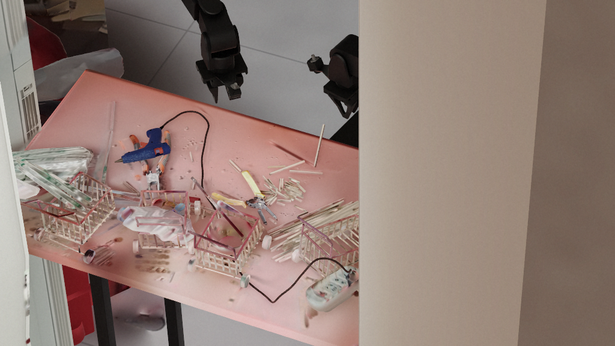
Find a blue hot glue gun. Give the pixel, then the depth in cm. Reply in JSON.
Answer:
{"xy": [154, 143], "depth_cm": 458.6}

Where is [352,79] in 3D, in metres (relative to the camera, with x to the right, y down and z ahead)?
(0.096, -0.199, 4.380)

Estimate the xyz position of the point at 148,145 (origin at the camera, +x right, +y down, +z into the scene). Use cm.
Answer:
(-35.6, -6.2, 458.5)

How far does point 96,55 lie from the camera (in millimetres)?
5081

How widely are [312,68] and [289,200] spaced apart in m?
0.293

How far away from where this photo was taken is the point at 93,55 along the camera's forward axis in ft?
16.673

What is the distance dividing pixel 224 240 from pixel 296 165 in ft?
1.006

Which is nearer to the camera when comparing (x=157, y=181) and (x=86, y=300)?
(x=157, y=181)

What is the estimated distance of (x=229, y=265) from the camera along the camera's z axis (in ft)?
14.040

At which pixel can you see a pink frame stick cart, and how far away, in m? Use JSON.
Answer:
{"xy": [300, 254], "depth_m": 4.330}

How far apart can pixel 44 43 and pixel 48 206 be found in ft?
4.001

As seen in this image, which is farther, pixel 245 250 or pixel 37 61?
pixel 37 61

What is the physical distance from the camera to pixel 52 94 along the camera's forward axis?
4.969 meters

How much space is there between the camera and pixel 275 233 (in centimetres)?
442.9

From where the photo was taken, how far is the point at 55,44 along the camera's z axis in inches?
217.35

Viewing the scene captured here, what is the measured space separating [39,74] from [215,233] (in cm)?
91.0

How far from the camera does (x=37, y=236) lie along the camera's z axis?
173.52 inches

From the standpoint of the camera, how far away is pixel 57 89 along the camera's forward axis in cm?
498.4

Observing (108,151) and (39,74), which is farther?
(39,74)
